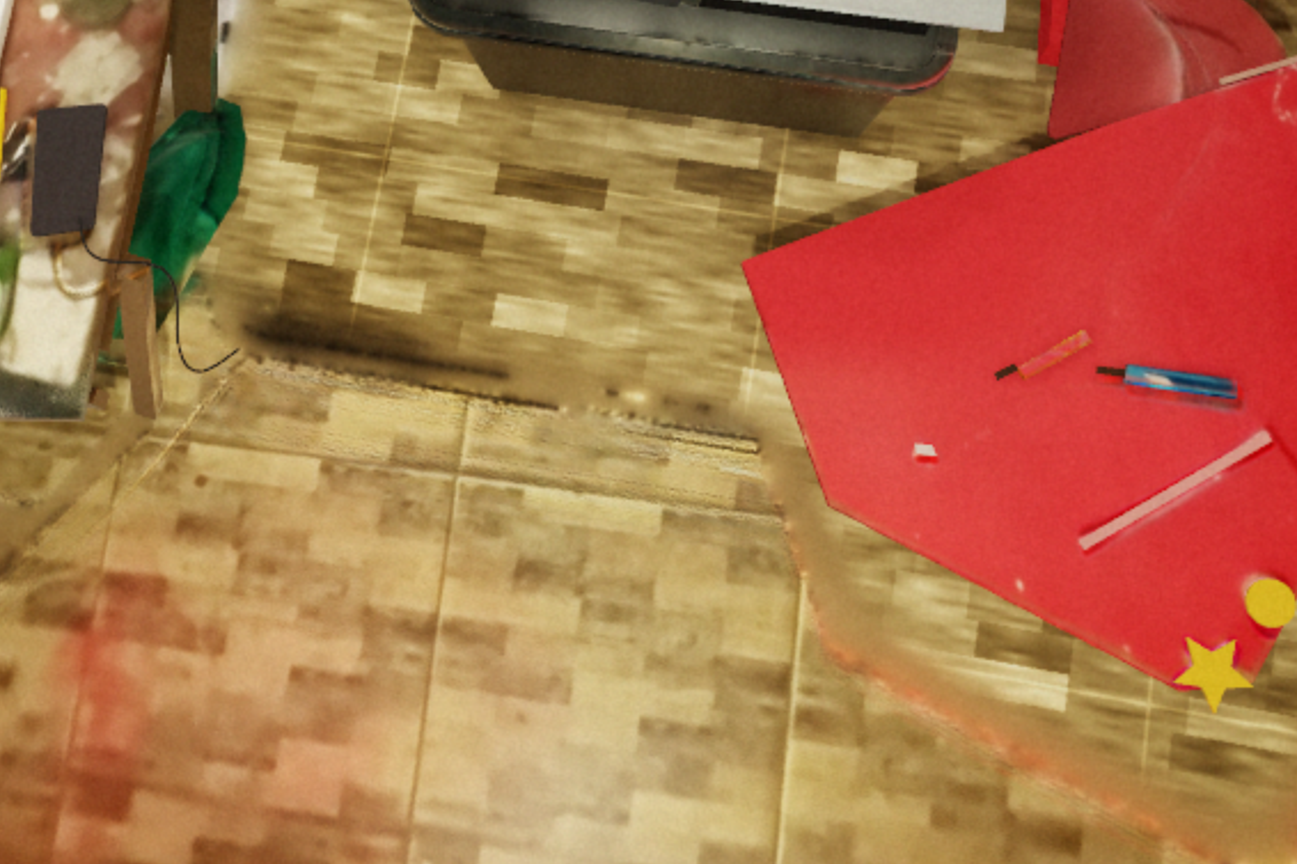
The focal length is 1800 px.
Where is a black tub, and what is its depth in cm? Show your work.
Location: (849, 63)
Edges: (422, 22), (934, 86)
Span in pixels = sqrt((934 - 422)^2 + (86 - 22)^2) = 516 px
True span: about 65.2 cm
Depth = focal length * true span / span in pixels = 1800 * 65.2 / 516 = 227.4 cm
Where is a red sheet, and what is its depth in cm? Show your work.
Location: (1110, 248)
Edges: (1025, 156), (1214, 650)
Span in pixels = sqrt((1214 - 1025)^2 + (650 - 156)^2) = 529 px
True span: about 69.6 cm
Depth = focal length * true span / span in pixels = 1800 * 69.6 / 529 = 236.8 cm
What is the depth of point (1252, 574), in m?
2.356
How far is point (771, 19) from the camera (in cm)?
231.9
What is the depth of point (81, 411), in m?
2.220
